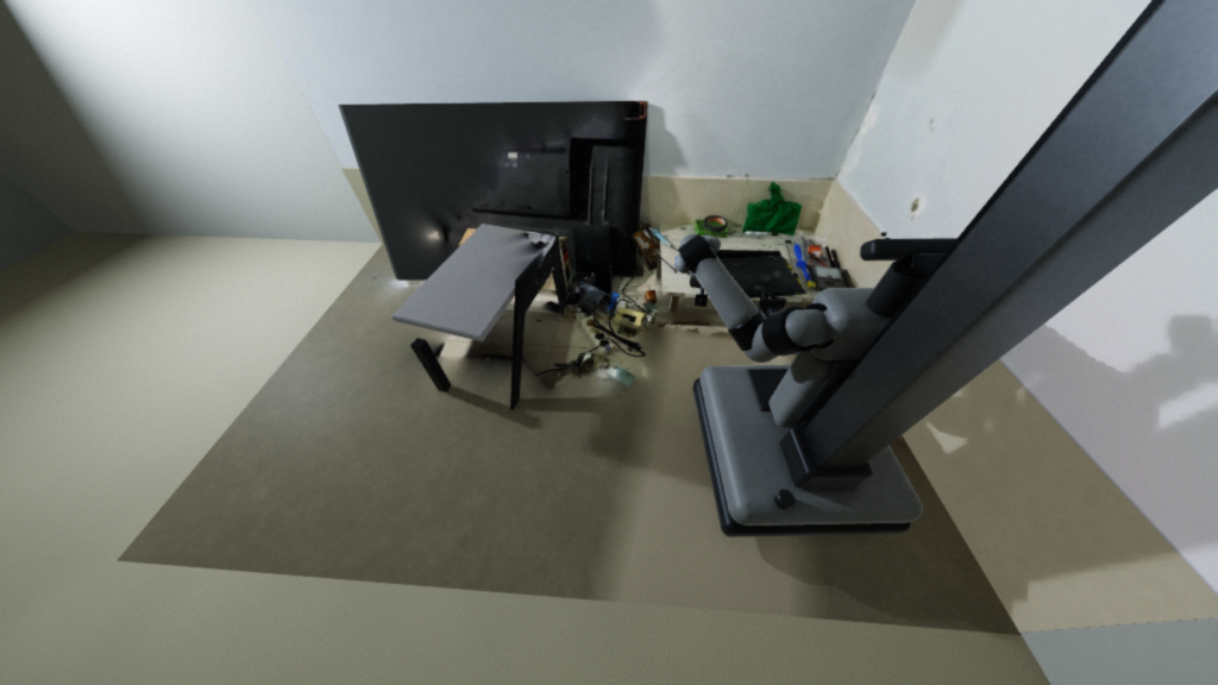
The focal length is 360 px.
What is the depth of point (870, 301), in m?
0.709
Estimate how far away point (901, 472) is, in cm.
93.4
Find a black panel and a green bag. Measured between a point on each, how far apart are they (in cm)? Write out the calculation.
Black panel: at (585, 238), depth ≈ 162.8 cm
Green bag: at (776, 213), depth ≈ 163.0 cm
Difference in the image plane ≈ 85.8 cm
Depth difference = 163.0 - 162.8 = 0.2 cm
Distance = √(difference in the image plane² + depth difference²) = √(85.8² + 0.2²) = 85.8 cm
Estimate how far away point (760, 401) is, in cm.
106.5
